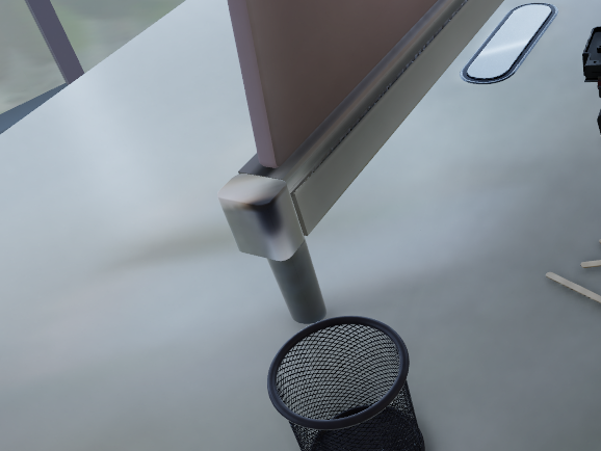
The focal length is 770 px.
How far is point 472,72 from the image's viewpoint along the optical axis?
3.038 ft

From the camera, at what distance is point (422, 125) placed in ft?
2.839

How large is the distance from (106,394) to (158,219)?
0.797ft

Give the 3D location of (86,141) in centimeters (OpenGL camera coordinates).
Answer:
(-28.0, 10.9, -103.8)

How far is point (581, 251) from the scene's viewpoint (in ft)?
2.113

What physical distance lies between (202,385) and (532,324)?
0.273 m

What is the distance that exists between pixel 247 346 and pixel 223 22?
2.411ft

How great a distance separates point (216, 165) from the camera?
2.977 ft

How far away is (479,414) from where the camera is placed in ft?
1.778

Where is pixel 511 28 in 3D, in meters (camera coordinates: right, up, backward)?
(0.272, 0.254, -0.990)

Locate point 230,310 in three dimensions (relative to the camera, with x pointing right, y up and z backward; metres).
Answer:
(-0.063, -0.077, -0.701)

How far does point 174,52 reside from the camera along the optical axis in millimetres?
1203

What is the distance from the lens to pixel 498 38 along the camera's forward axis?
0.976 metres

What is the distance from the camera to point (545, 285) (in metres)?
0.625

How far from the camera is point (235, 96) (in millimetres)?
1036

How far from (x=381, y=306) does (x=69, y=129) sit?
0.607 metres

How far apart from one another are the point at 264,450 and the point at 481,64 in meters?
0.573

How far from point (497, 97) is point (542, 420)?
1.483ft
